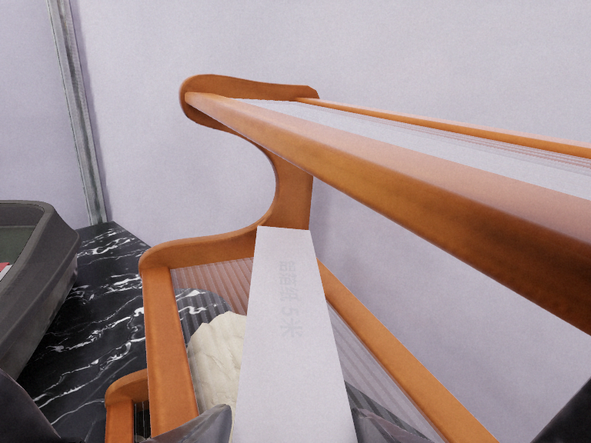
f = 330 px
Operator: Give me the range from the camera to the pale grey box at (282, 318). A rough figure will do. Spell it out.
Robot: sixteen centimetres
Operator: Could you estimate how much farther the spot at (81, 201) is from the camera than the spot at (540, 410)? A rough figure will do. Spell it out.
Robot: forty-five centimetres
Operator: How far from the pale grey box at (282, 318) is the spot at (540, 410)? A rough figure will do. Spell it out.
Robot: twenty-five centimetres
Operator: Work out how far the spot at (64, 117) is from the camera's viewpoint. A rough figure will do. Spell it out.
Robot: sixty-five centimetres
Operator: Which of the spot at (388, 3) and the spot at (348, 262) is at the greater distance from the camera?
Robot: the spot at (348, 262)
